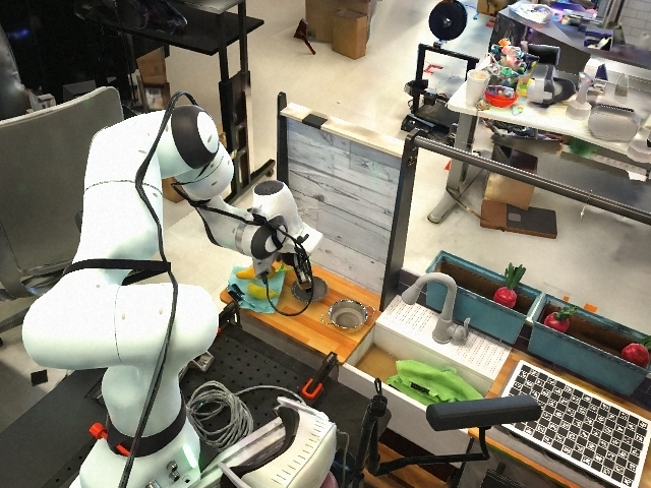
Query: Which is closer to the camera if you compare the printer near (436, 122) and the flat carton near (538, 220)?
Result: flat carton
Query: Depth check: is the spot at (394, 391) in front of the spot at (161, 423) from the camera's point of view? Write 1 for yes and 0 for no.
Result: 0
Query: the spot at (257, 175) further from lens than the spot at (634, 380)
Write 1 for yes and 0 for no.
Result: 1
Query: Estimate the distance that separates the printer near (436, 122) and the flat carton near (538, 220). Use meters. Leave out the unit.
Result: 0.86
